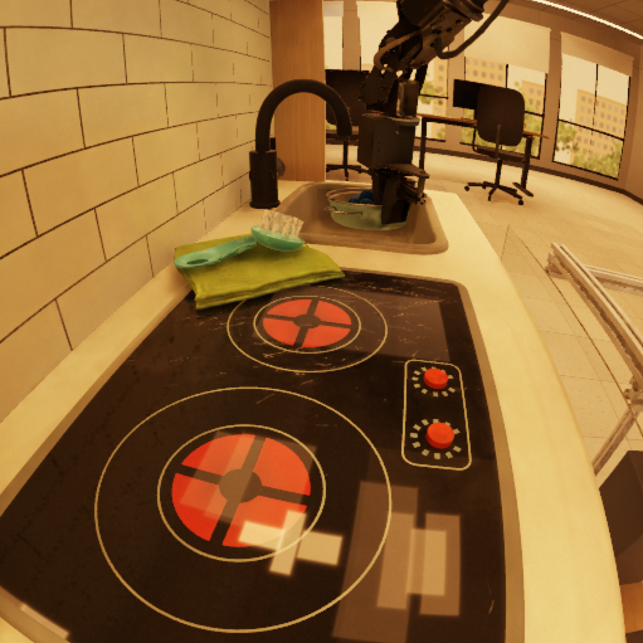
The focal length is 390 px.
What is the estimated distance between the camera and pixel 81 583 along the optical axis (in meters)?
0.086

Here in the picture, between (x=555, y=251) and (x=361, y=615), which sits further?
(x=555, y=251)

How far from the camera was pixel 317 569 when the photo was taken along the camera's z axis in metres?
0.104

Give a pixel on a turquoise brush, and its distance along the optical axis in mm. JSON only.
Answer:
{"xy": [269, 239], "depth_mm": 273}

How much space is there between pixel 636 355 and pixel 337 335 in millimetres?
252

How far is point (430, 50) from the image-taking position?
10.66 inches

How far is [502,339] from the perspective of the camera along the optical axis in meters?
0.225

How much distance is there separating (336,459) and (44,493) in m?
0.115

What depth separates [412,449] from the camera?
0.484 ft

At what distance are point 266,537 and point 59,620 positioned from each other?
0.074 metres

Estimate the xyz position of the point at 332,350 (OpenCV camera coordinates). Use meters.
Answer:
(0.006, 0.015, 0.201)

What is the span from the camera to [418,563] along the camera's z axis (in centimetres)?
10.6

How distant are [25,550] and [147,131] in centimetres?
26.2

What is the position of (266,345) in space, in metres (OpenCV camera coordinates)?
(-0.029, 0.013, 0.202)

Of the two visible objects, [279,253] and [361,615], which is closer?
[361,615]

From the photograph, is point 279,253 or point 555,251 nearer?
point 279,253

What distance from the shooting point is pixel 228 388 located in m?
0.173

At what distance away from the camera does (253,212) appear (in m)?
0.421
